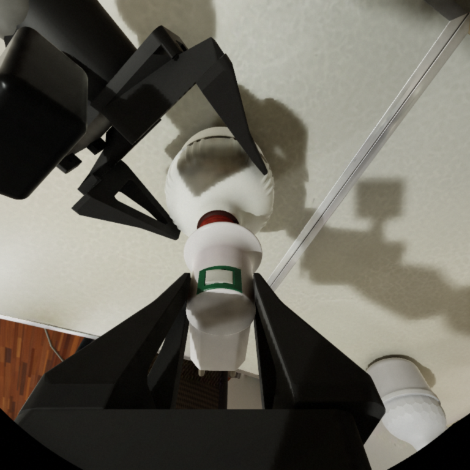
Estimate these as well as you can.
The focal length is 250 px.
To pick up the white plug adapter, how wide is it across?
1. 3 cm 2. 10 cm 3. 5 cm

1

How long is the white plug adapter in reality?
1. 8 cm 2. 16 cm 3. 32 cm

1

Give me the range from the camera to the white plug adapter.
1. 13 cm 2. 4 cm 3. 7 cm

1

